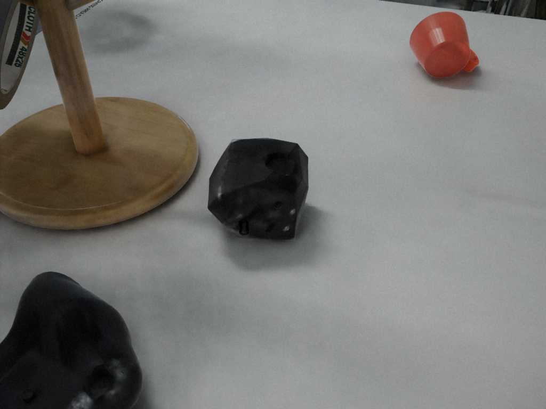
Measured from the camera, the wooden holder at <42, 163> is 39.7cm away.
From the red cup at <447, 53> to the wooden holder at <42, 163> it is 38.7cm.
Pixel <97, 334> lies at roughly 24.5cm from the camera.
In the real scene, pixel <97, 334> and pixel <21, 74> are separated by 24.8cm, point to point.
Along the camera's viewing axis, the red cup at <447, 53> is 51.6cm out.
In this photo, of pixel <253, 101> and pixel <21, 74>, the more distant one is pixel <253, 101>.
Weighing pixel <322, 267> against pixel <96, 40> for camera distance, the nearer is pixel <322, 267>.
